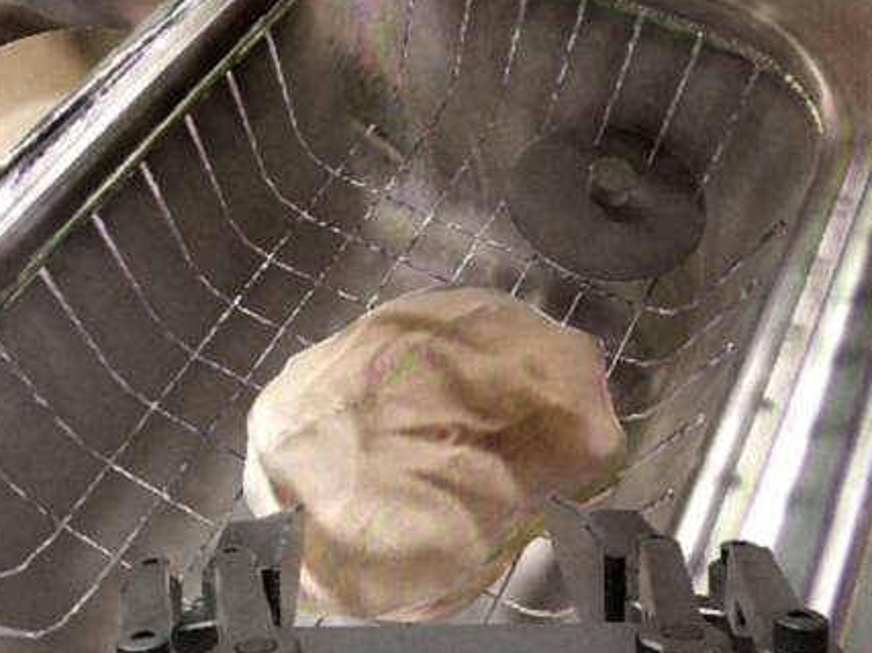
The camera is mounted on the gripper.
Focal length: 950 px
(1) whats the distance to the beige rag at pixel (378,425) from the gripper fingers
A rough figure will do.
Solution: Roughly 7 centimeters
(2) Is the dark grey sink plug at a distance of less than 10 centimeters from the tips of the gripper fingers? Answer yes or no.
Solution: No
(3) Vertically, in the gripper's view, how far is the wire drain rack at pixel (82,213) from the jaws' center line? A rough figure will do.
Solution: Up: 7 centimeters
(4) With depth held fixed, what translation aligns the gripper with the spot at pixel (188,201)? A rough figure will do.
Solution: Left: 8 centimeters; up: 8 centimeters
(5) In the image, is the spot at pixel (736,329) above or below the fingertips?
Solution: Above
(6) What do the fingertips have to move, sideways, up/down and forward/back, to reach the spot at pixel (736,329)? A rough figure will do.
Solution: Right: 10 centimeters; up: 4 centimeters; forward: 6 centimeters
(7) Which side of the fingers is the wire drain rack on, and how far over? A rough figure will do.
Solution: Left: 10 centimeters
